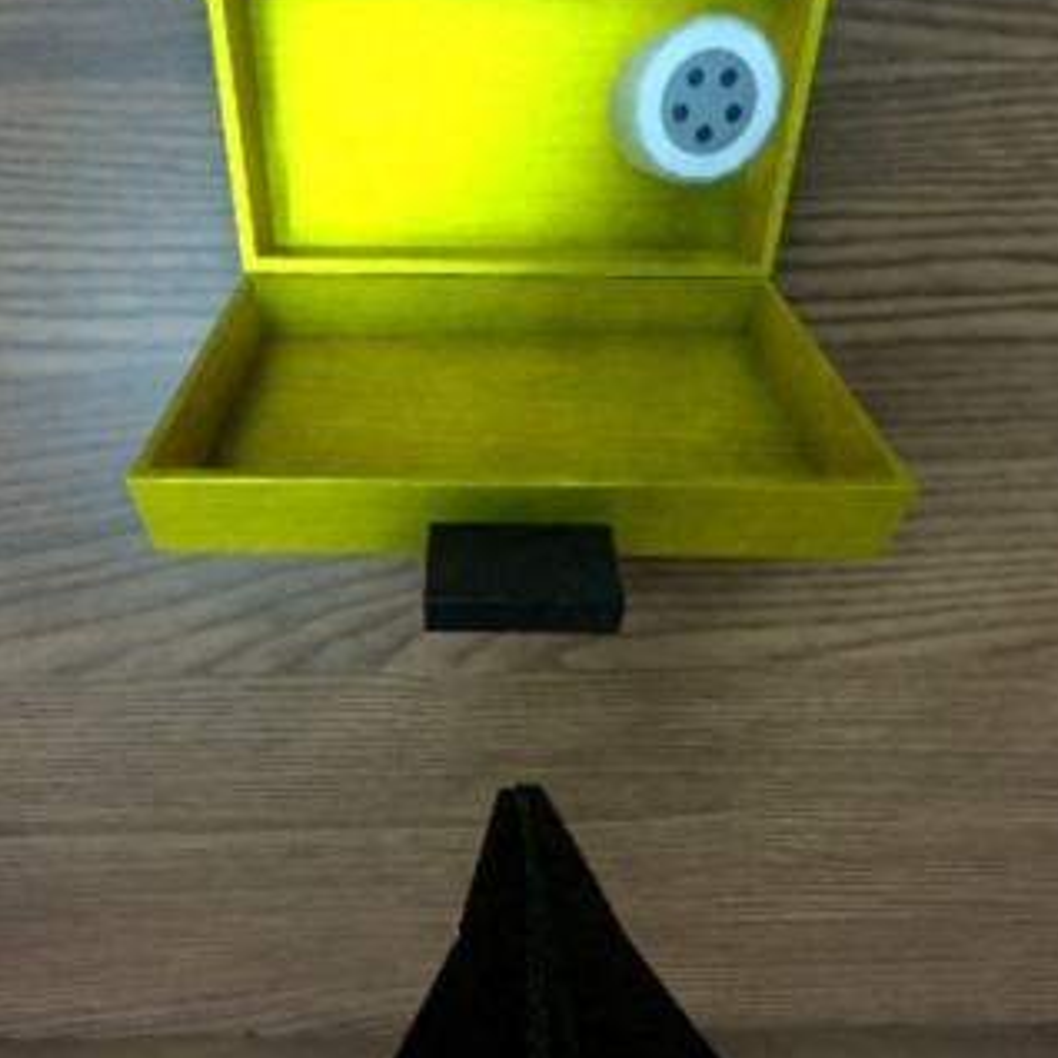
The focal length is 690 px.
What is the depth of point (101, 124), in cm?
16.9
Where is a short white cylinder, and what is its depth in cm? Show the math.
Location: (697, 134)
Edge pixels: (609, 89), (778, 107)
Apparent size = sqrt((778 - 609)**2 + (107 - 89)**2) = 170 px
True size ~ 3.6 cm
Depth = focal length * true size / apparent size = 690 * 3.6 / 170 = 14.6 cm
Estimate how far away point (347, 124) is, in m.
0.164
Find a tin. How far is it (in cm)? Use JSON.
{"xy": [384, 24], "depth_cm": 15.5}
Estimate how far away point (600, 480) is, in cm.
10.7
